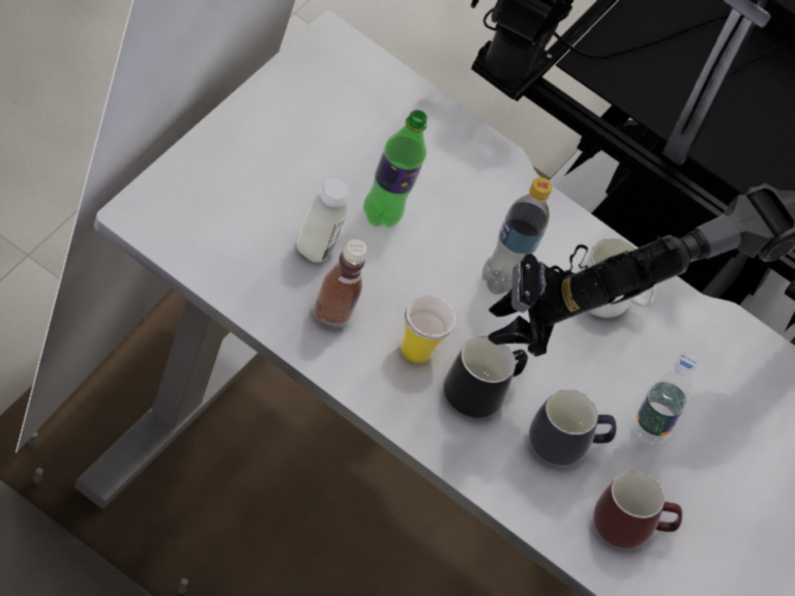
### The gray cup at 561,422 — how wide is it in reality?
I'd say 0.10 m.

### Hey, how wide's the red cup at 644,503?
I'd put it at 0.11 m.

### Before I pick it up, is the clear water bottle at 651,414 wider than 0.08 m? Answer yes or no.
no

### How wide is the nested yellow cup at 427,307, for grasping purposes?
About 0.07 m, judging by the image.

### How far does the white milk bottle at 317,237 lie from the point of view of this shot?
I'd estimate 4.61 m.

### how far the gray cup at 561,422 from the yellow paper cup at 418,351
Estimated: 0.23 m.

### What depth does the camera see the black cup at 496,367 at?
About 4.59 m.

